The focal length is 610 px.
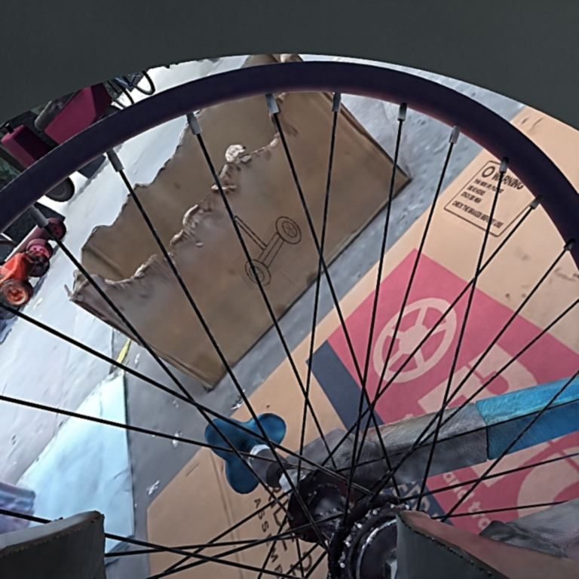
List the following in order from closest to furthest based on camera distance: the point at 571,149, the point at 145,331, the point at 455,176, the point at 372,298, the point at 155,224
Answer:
1. the point at 571,149
2. the point at 372,298
3. the point at 455,176
4. the point at 145,331
5. the point at 155,224

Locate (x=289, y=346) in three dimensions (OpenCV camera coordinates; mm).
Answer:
(1, 110, 1187)

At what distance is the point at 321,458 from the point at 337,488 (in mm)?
53

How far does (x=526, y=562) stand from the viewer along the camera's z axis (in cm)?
6.4

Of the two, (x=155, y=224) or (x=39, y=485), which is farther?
(x=39, y=485)

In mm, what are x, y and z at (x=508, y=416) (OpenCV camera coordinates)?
(176, 102, 493)

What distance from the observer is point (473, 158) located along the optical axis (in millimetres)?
1125

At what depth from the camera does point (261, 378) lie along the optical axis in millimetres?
1192

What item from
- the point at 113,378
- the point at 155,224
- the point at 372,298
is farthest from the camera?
the point at 113,378

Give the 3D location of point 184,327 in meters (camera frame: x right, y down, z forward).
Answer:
(-0.217, 0.079, 1.265)

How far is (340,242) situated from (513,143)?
2.944ft

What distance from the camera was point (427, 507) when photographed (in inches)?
27.64

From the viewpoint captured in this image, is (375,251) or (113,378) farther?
(113,378)

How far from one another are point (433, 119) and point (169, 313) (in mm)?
710

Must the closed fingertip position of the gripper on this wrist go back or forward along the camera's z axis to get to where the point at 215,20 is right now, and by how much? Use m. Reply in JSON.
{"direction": "back", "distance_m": 0.089}

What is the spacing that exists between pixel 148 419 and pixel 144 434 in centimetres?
4.7

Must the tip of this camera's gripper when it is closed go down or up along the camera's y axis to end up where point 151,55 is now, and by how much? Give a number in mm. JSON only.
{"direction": "up", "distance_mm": 51}

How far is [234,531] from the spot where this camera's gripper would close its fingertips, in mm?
890

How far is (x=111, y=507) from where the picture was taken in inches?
50.07

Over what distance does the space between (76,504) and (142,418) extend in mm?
240

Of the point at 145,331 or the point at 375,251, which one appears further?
the point at 145,331

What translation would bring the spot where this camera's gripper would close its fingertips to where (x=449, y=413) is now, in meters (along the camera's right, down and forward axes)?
(0.134, 0.053, 0.380)

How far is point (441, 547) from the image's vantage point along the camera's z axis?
7.7cm

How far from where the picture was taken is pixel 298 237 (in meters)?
1.244

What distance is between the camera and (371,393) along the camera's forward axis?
89.6 centimetres

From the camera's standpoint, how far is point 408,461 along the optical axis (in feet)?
1.477

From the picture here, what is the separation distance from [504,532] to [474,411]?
18.2cm
